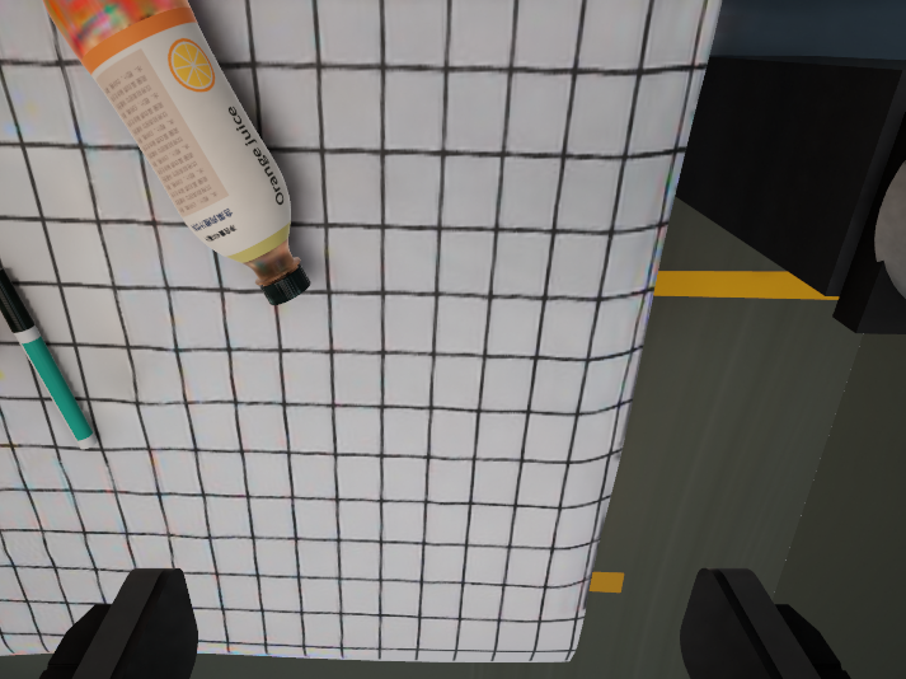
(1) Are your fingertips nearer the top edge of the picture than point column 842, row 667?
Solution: Yes.
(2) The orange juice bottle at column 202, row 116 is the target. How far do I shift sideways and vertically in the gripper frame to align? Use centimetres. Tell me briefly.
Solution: Go 11.7 cm left and 4.8 cm up.
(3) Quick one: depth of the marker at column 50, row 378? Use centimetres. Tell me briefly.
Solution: Its depth is about 45.1 cm.
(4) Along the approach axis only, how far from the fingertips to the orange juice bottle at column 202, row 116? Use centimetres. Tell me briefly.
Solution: That'd be 26.6 cm.
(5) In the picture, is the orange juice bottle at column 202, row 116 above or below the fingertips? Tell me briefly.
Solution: The orange juice bottle at column 202, row 116 appears above the fingertips in the picture.
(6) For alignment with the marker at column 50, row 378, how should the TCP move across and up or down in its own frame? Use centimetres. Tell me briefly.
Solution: You'd move 27.6 cm left and 13.7 cm down.
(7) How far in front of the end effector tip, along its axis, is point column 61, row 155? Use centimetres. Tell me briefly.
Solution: 32.6 cm more.
